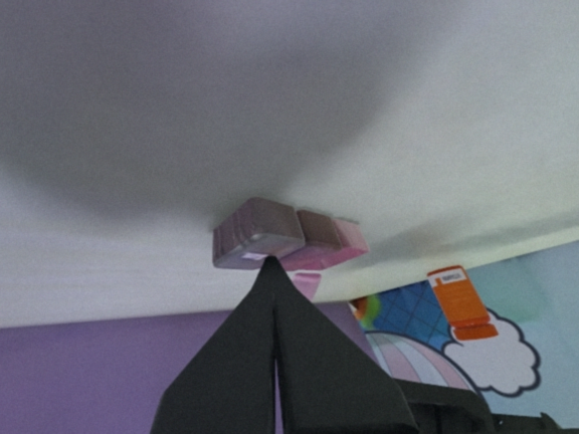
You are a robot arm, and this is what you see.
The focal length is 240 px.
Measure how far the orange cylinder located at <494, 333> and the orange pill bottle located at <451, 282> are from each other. around 77 mm
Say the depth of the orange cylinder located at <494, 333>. around 361 mm
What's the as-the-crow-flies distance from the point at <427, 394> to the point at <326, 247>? around 130 mm
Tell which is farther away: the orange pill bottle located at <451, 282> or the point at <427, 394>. the orange pill bottle located at <451, 282>
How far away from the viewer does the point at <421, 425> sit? around 173 mm
